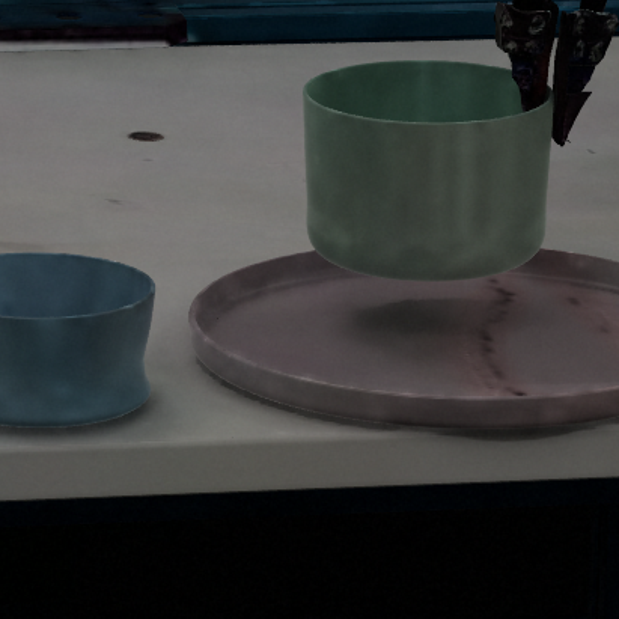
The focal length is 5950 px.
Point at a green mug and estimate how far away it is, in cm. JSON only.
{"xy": [393, 163], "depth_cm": 293.0}
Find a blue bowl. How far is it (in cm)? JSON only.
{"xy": [67, 344], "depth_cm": 281.9}
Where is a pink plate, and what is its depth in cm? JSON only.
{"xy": [553, 369], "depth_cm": 293.9}
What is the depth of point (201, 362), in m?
2.947
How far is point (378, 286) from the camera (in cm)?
307.1
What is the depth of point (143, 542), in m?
3.718
